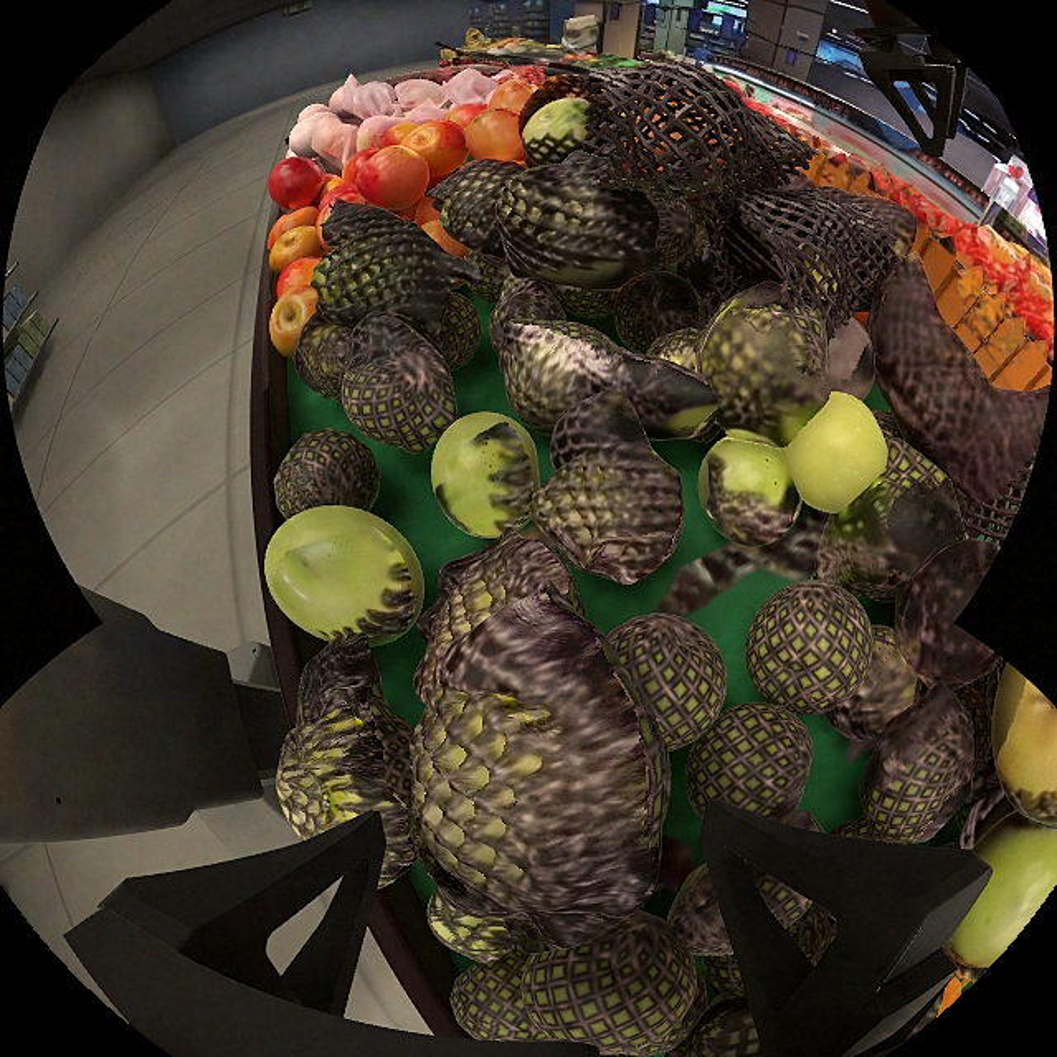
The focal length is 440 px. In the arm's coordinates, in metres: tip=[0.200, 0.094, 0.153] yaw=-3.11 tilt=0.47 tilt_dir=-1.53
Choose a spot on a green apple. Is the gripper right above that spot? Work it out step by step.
Green apple: pixel (833, 483)
Going straight down, the gripper lands at: (538, 793)
Offset right in the image ≈ 0.157 m
Offset up in the image ≈ 0.137 m
Image right, in the arm's axes = (cos(yaw), sin(yaw)) = (cos(-3.11), sin(-3.11)) = (-1.000, -0.032)
Image up, in the arm's axes = (-sin(yaw), cos(yaw)) = (0.032, -1.000)
Move = offset right × image right + offset up × image up = 0.157 × (-1.000, -0.032) + 0.137 × (0.032, -1.000) = (-0.153, -0.142) m
New position = tip + move = (0.200, 0.094) + (-0.153, -0.142) = (0.047, -0.048) m
Length of the move = √((-0.153)² + (-0.142)²) = 0.209 m
Lined up (within 0.02 m)? 0.209 ≥ 0.02, so no
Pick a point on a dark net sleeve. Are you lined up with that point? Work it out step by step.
Dark net sleeve: pixel (849, 213)
Going straight down, the gripper lands at: (538, 793)
Offset right in the image ≈ 0.178 m
Offset up in the image ≈ 0.263 m
Image right, in the arm's axes = (cos(yaw), sin(yaw)) = (cos(-3.11), sin(-3.11)) = (-1.000, -0.032)
Image up, in the arm's axes = (-sin(yaw), cos(yaw)) = (0.032, -1.000)
Move = offset right × image right + offset up × image up = 0.178 × (-1.000, -0.032) + 0.263 × (0.032, -1.000) = (-0.170, -0.269) m
New position = tip + move = (0.200, 0.094) + (-0.170, -0.269) = (0.030, -0.175) m
Length of the move = √((-0.170)² + (-0.269)²) = 0.318 m
Lined up (within 0.02 m)? 0.318 ≥ 0.02, so no
